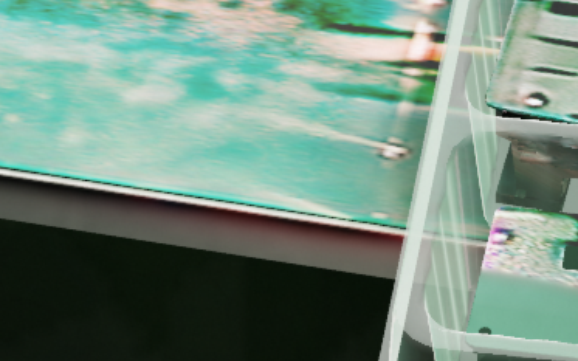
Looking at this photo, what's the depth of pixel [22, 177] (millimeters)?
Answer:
1080 millimetres
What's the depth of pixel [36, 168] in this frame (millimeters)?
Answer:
1082 millimetres
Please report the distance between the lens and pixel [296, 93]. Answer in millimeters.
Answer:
1100 millimetres
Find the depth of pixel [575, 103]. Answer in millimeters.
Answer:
1006 millimetres
